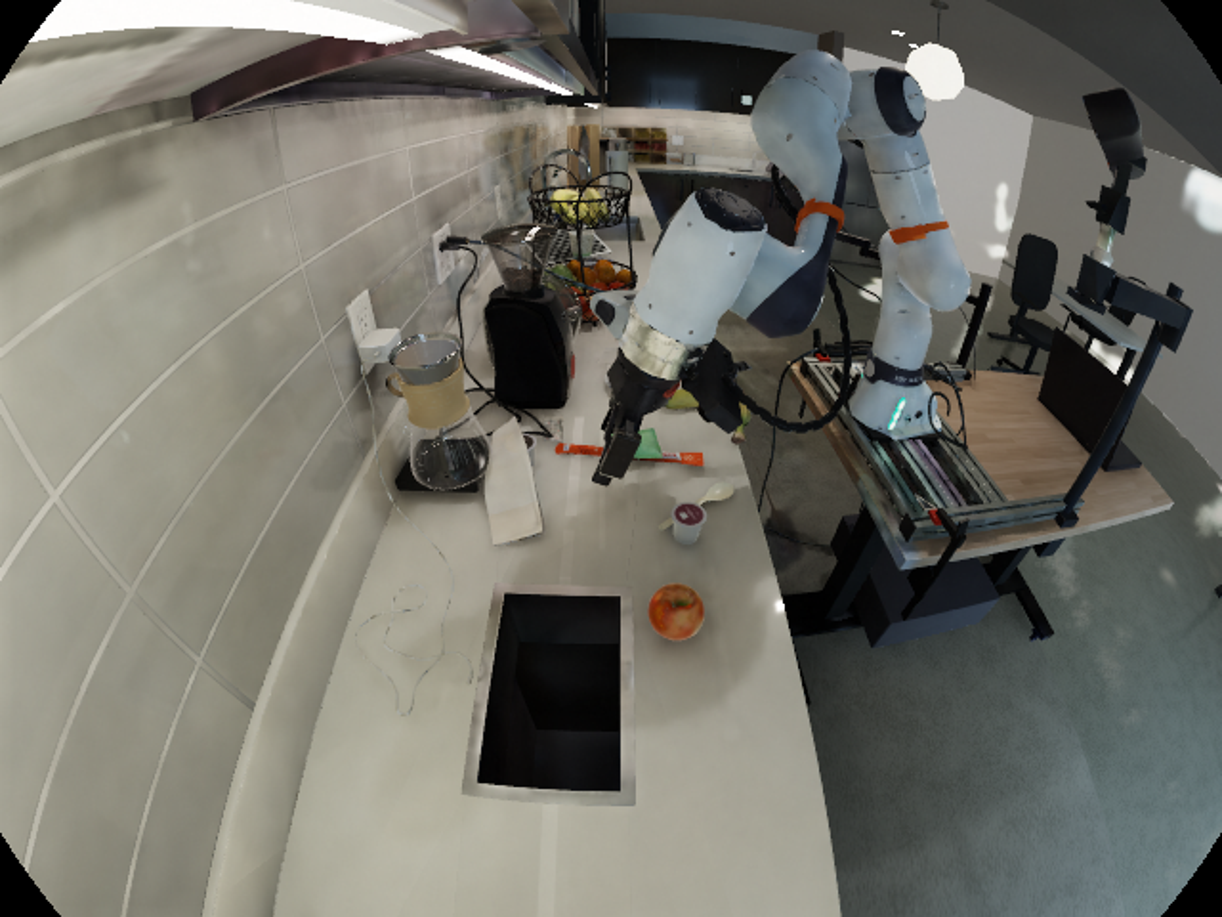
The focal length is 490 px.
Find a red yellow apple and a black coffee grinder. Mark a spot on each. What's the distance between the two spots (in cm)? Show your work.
Red yellow apple: at (680, 602), depth ~ 54.9 cm
Black coffee grinder: at (520, 356), depth ~ 88.1 cm
Offset across the image ~ 43.1 cm
Depth offset = 88.1 - 54.9 = 33.2 cm
Total distance = sqrt(offset across the image**2 + depth offset**2) = sqrt(43.1**2 + 33.2**2) = 54.4 cm
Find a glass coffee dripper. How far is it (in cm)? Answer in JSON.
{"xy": [442, 396], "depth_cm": 66.1}
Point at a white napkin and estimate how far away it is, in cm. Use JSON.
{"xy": [508, 499], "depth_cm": 74.9}
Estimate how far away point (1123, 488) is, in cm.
79.6
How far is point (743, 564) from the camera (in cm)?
66.8
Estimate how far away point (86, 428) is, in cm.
20.9
